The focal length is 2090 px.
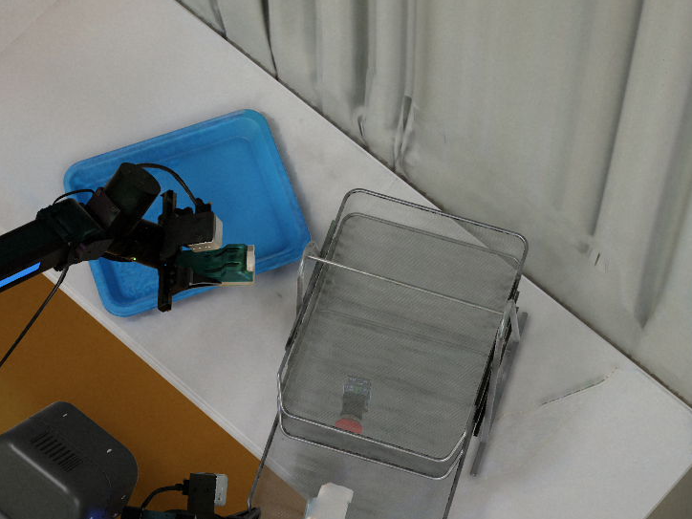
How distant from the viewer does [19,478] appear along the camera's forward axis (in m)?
2.458

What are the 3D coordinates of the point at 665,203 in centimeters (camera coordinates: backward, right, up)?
(-255.7, 39.1, 6.9)

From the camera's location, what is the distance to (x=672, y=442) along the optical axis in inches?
115.01

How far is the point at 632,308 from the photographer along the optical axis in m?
2.855

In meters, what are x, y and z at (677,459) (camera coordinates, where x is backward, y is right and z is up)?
(-2.911, 0.461, -0.278)

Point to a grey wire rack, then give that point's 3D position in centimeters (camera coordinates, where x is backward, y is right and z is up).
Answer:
[428, 333], at (-283.9, 11.2, -10.0)

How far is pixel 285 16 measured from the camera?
2987 millimetres

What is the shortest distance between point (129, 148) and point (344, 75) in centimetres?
35.2

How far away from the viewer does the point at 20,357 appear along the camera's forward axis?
12.364 ft

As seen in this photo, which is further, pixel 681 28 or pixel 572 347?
pixel 572 347

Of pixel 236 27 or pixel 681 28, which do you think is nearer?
pixel 681 28

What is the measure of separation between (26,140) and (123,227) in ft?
1.750

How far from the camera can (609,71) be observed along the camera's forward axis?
7.867ft

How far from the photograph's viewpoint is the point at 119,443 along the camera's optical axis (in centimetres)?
251.5

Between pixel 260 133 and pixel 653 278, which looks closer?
pixel 653 278

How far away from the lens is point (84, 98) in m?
3.170

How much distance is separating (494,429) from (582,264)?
26.8cm

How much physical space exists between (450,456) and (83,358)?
1.187 metres
